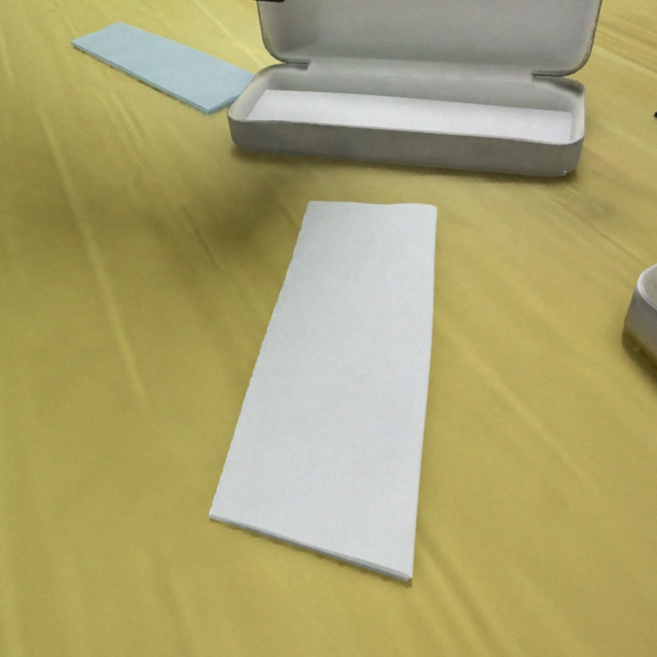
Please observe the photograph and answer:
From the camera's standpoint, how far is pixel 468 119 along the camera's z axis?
0.30m

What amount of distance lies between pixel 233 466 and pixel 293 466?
0.02m

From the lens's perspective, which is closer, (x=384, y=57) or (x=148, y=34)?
(x=384, y=57)

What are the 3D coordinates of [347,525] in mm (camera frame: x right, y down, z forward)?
(5, 48, 160)

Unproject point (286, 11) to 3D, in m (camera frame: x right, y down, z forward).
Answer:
(-0.021, -0.161, 0.328)

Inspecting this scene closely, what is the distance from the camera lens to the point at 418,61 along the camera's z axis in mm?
311

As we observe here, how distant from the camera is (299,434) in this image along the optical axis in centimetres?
18.1

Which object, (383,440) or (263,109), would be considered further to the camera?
(263,109)

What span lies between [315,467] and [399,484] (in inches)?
0.90

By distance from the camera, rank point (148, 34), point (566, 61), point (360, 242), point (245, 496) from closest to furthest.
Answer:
point (245, 496) → point (360, 242) → point (566, 61) → point (148, 34)

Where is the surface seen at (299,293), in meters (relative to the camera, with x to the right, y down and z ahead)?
(-0.010, -0.012, 0.225)

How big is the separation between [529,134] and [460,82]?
0.05m

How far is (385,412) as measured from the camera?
0.18m

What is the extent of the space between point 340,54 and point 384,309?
0.569 ft

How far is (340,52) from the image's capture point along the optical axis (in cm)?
32.9

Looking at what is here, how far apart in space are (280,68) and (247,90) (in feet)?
0.10

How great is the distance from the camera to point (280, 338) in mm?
210

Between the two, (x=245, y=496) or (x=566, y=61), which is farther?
(x=566, y=61)

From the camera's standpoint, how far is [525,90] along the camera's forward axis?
0.30 meters

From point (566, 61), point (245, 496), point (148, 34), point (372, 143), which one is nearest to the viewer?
point (245, 496)

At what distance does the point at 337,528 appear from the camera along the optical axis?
16.0 centimetres

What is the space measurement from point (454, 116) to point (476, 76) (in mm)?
22

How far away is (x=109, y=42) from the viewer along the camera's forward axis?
40.7cm
